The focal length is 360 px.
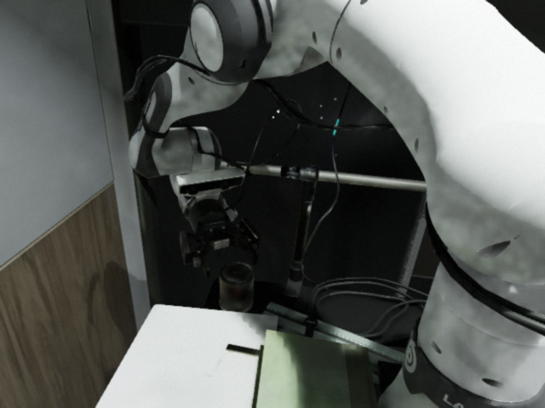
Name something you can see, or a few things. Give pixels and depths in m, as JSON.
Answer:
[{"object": "cable coil", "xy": [317, 291], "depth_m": 0.683}, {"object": "metal cup", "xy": [234, 283], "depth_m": 0.606}]

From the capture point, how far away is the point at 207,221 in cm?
71.3

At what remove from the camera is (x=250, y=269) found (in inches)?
25.23

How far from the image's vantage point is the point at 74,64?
0.916 m

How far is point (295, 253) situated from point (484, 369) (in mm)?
420

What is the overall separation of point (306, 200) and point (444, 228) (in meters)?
0.434

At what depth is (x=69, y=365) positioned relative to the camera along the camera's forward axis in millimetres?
1044

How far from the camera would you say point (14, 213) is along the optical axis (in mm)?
780

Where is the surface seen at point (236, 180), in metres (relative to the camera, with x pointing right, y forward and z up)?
(-0.072, 0.725, 0.047)

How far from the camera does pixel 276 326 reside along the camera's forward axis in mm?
542

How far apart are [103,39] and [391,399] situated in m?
1.109

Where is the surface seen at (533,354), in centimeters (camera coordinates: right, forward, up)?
(20.1, 27.9, -11.6)

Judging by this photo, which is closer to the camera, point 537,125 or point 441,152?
point 537,125

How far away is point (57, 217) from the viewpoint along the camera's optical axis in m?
0.919

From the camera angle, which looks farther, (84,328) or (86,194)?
(84,328)

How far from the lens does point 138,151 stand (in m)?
0.691

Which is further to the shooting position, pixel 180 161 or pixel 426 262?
pixel 426 262

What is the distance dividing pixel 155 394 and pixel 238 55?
0.407 m
